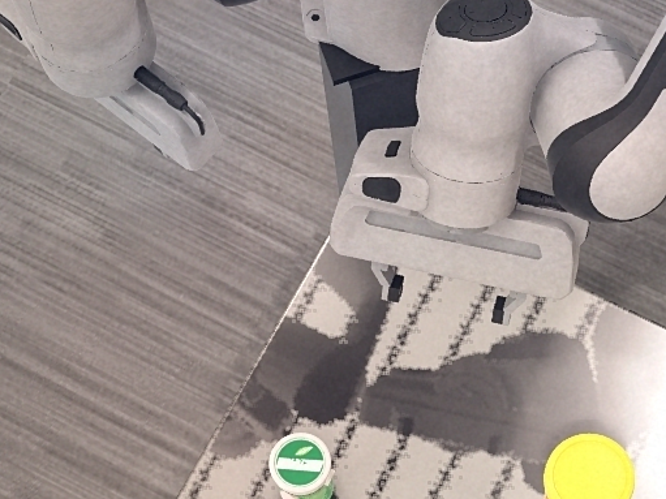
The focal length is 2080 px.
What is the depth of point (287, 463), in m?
1.776
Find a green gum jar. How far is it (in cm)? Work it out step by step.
Pixel: (297, 473)
Endpoints: (268, 465), (330, 465)
Size in pixels = 330 - 268 = 62 px
Physical size ~ 5.3 cm
Distance = focal length * physical size / size in pixels = 2080 * 5.3 / 62 = 177.8 cm
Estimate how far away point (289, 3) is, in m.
2.951
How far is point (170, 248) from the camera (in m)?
2.808
